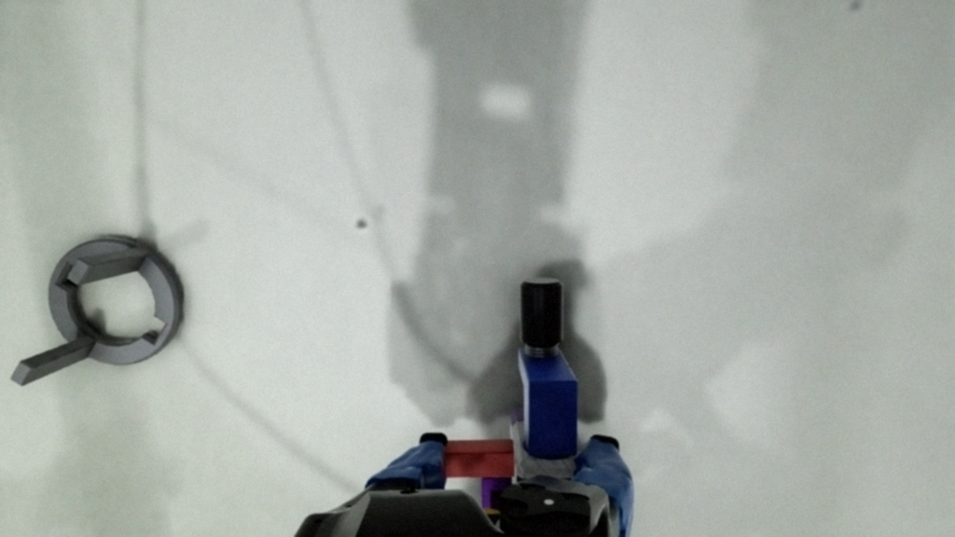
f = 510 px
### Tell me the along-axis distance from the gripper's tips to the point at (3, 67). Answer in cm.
Roughly 1 cm.

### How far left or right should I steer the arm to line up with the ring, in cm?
16 cm left, roughly.

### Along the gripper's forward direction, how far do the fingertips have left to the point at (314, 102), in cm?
Looks like 1 cm.

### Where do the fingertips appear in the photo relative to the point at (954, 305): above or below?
In the photo, the fingertips are below the point at (954, 305).

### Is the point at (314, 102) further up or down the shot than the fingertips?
The point at (314, 102) is further up in the shot.

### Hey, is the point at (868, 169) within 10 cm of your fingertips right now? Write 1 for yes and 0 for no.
0

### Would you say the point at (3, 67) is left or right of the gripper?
It's left for the point at (3, 67).

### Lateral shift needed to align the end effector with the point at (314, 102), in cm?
Should be 6 cm left.

